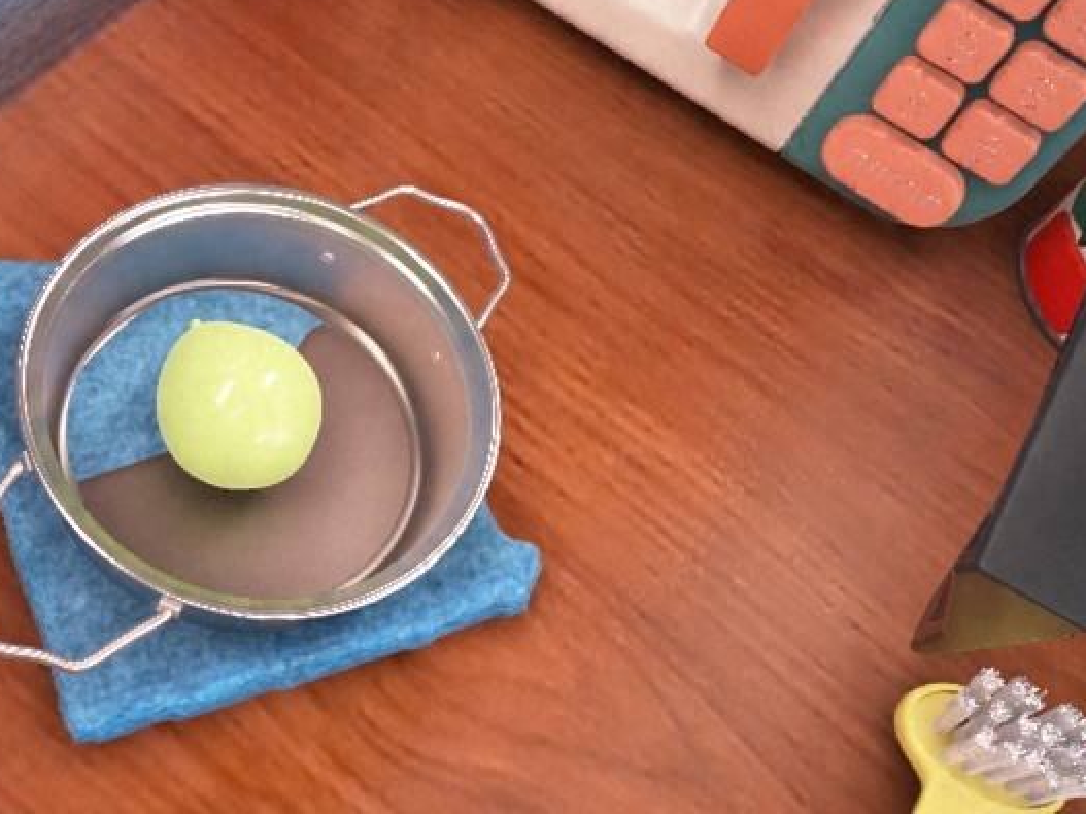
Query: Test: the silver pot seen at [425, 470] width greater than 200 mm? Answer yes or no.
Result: no
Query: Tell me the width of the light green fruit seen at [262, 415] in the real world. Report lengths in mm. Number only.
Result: 35
